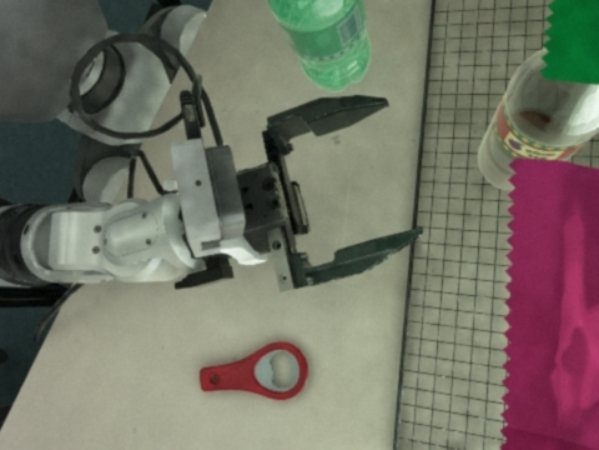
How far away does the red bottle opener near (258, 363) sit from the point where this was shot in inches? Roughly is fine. ~14 inches
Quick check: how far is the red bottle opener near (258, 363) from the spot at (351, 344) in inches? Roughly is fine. ~3 inches
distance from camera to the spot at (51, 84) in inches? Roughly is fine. ~16 inches
